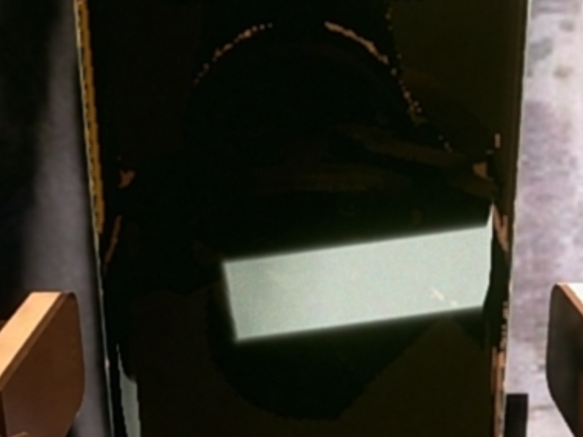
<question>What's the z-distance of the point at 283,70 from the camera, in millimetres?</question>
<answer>I'd estimate 135 millimetres.</answer>
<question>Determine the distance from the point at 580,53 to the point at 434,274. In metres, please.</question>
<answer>They're about 0.048 metres apart.</answer>
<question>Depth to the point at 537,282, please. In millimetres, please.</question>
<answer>Around 156 millimetres.</answer>
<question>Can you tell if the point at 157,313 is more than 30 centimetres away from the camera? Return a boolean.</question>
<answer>false</answer>
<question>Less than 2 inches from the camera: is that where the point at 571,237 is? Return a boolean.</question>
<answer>false</answer>
